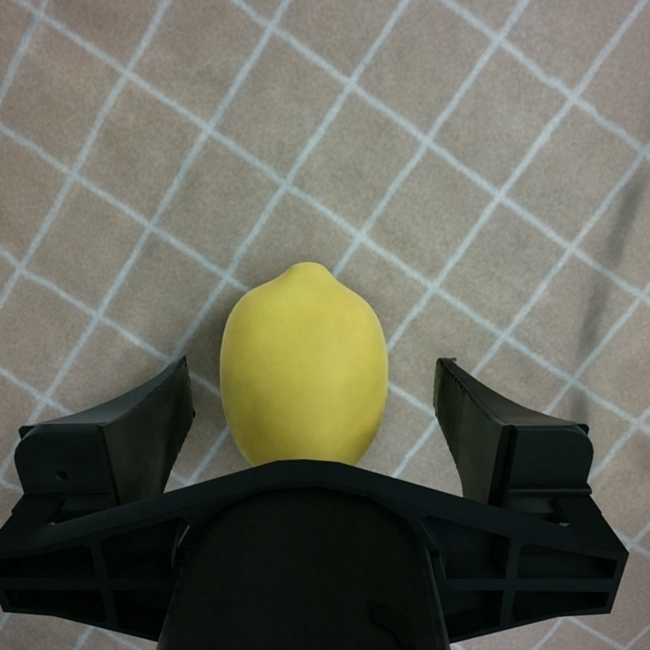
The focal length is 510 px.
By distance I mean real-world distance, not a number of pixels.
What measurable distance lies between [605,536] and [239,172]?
0.590 ft

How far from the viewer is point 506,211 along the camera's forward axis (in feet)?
0.714

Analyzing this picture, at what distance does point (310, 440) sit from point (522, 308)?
4.57 inches

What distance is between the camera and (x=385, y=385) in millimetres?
194

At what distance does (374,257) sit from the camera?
0.222 m

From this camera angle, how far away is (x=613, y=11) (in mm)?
202

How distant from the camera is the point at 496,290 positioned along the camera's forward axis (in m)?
0.223

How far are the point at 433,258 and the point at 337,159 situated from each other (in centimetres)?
5.9

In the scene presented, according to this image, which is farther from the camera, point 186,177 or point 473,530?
point 186,177

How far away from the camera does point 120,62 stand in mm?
207

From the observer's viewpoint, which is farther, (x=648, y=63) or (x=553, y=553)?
(x=648, y=63)

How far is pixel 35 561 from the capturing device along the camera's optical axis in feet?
0.392

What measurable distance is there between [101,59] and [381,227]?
13.3cm

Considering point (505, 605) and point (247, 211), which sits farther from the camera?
point (247, 211)

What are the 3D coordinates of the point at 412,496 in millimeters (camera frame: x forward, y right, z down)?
(109, 19, 37)

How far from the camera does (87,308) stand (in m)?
0.227

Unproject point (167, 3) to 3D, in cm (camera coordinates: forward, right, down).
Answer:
(20.2, -6.3, -12.8)
